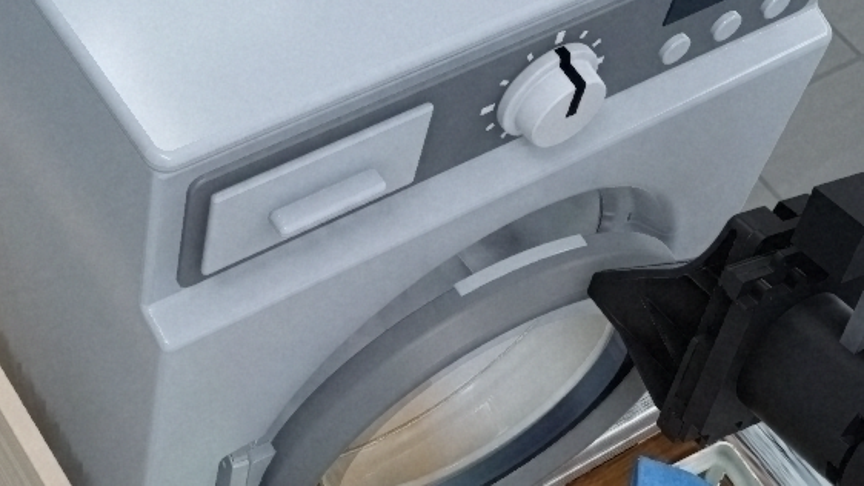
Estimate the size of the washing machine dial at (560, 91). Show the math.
Physical span ≈ 4.7 cm
Opposite edges: (517, 135), (596, 56)
Span in pixels = √((596 - 517)² + (135 - 56)²) = 112 px
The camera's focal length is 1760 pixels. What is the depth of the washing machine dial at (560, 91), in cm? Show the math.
Depth = focal length · physical span / span in pixels = 1760 · 4.7 / 112 = 73.9 cm
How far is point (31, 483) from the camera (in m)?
0.761
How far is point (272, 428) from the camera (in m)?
0.959
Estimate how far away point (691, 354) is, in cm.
69.9
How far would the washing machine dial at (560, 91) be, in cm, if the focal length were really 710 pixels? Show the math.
Depth = focal length · physical span / span in pixels = 710 · 4.7 / 112 = 29.8 cm
